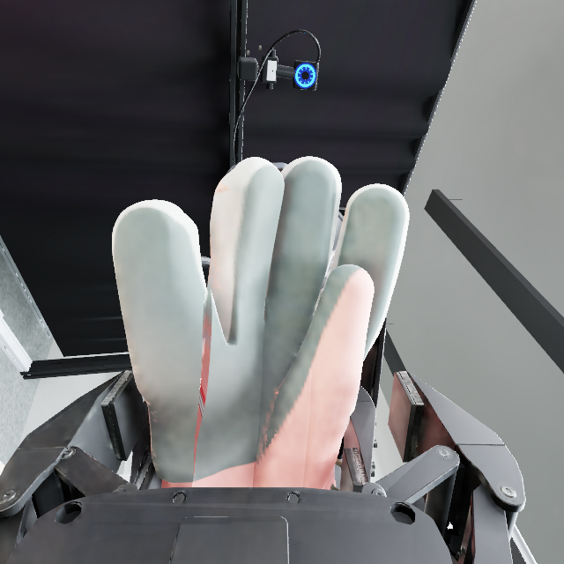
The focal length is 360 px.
Query: Do we move right or left to line up with the spot at (522, 553)?
Result: right
Query: As the gripper's camera sees it, which way, up or down, to aim at the spot at (522, 553)?
Result: down
Query: How much further along its pointing direction must the tool tip go to reach the level of the spot at (522, 553) (mm)?
Result: 87 mm
